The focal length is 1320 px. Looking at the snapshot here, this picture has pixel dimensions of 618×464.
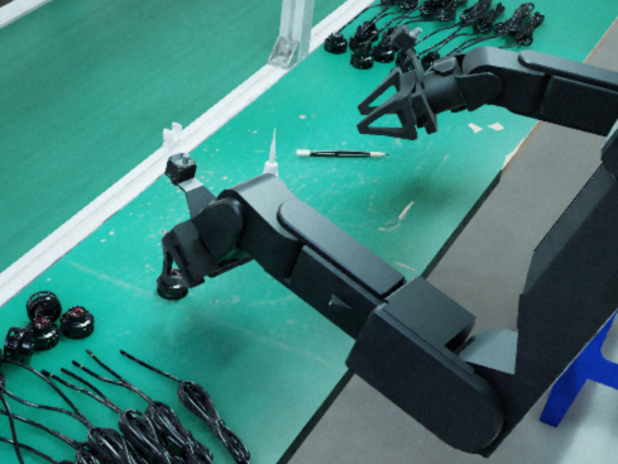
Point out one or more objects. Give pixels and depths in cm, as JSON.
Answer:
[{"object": "cable", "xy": [220, 424], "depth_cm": 138.8}]

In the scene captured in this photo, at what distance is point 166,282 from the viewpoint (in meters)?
1.539

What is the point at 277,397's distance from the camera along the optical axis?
146.2 centimetres

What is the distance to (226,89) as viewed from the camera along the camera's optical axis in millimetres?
2053

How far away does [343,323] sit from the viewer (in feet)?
4.466

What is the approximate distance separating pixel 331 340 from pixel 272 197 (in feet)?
0.783

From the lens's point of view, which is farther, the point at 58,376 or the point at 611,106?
the point at 611,106

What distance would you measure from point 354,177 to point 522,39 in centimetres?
58.6

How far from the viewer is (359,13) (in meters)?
2.236

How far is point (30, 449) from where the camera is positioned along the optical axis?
1.348 meters

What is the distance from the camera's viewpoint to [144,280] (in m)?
1.617

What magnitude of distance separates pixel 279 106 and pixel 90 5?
1.462 feet

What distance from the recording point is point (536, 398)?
1.246 metres

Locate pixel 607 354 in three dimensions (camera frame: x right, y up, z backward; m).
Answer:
(0.630, -0.259, -2.783)

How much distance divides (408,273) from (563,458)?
96.9 cm

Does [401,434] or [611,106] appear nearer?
[611,106]

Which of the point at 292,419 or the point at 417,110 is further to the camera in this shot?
the point at 417,110

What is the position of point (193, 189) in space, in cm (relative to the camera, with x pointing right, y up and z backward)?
(-12.9, 4.8, -148.6)
